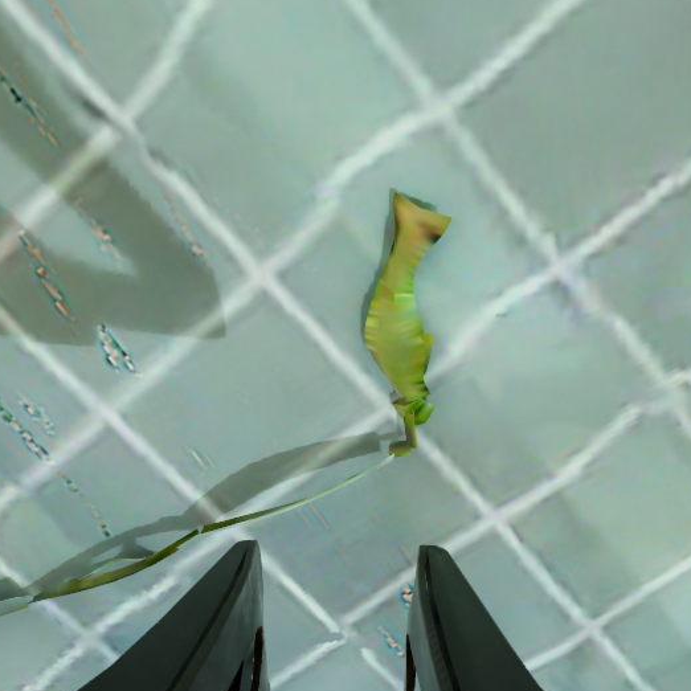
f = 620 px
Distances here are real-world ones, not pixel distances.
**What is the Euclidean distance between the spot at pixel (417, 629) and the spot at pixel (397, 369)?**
The actual distance between the spot at pixel (417, 629) and the spot at pixel (397, 369) is close to 6.0 cm.

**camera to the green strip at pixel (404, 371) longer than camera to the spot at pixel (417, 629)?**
Yes.

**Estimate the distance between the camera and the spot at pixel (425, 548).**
The distance between the lens and the spot at pixel (425, 548) is 9.2 cm.

